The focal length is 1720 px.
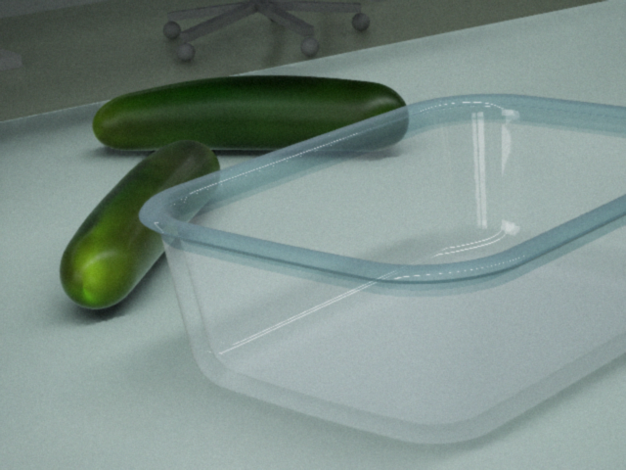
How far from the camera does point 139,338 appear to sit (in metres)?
0.621

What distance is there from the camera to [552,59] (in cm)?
102.2

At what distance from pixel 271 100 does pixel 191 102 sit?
0.042 meters

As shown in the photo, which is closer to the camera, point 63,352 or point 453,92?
point 63,352

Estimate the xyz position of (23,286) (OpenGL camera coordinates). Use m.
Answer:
(-0.115, -0.020, -0.686)

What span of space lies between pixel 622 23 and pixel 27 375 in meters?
0.621

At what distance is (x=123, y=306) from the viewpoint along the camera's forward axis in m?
0.655

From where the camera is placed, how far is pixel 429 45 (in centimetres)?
108.5

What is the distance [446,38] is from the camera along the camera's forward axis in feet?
3.614

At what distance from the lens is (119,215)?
2.164 ft

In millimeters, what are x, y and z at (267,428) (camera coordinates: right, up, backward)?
(-14, -60, -538)

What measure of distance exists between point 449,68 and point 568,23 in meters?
0.142

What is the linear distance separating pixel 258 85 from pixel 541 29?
319mm

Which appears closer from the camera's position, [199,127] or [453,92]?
[199,127]

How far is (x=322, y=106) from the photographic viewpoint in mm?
831

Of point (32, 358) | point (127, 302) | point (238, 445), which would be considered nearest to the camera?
point (238, 445)

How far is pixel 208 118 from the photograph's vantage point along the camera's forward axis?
849 millimetres
